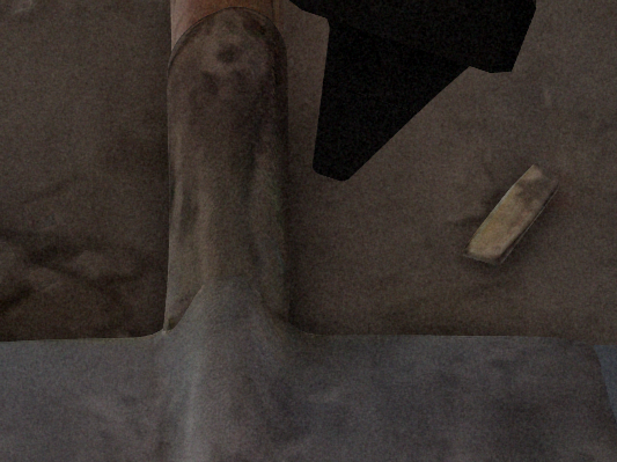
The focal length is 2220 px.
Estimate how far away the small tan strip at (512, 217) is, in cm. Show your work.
True span ≈ 1.4 cm
Edges: (496, 205), (527, 229)
Span in the image = √((527 − 496)² + (229 − 205)²) = 39 px
Distance = focal length × true span ÷ span in the image = 2220 × 1.4 ÷ 39 = 79.7 cm
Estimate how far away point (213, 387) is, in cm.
63.5
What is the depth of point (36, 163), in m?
0.768
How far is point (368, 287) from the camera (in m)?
0.732
